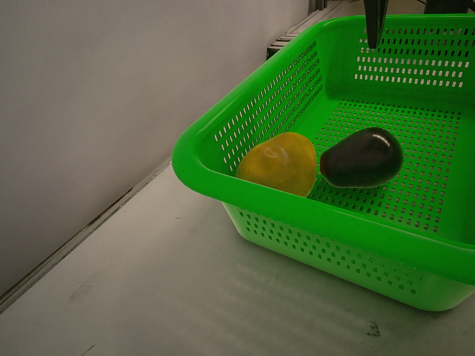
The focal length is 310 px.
Input: Before I do anything, I need to know how wide the dark avocado @ (366, 150) is. Report lengths in m. Digits only.
Output: 0.072
Input: Which is nearer to us in this shot, the green plastic basket @ (435, 284) or the dark avocado @ (366, 150)?
Output: green plastic basket
